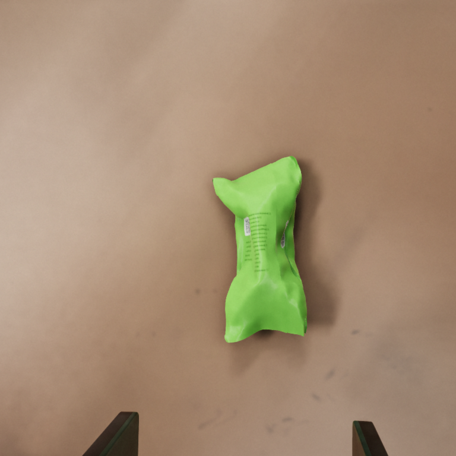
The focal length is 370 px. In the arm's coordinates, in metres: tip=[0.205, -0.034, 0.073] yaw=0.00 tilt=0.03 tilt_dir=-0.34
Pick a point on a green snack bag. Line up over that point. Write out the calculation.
Green snack bag: at (270, 226)
Spot straight below the gripper: (257, 338)
Error right in the image ≈ 0.008 m
Error up in the image ≈ 0.084 m
Image right, in the arm's axes = (cos(yaw), sin(yaw)) = (cos(0.00), sin(0.00)) = (1.000, 0.000)
Image up, in the arm's axes = (-sin(yaw), cos(yaw)) = (0.000, 1.000)
Move = error right * image right + error up * image up = 0.008 * (1.000, 0.000) + 0.084 * (0.000, 1.000) = (0.008, 0.084) m
Goal = tip + move = (0.205, -0.034) + (0.008, 0.084) = (0.213, 0.050) m
Length of the move = sqrt(0.008^2 + 0.084^2) = 0.084 m
Lined up before the move (within 0.02 m)? 0.084 >= 0.02, so no
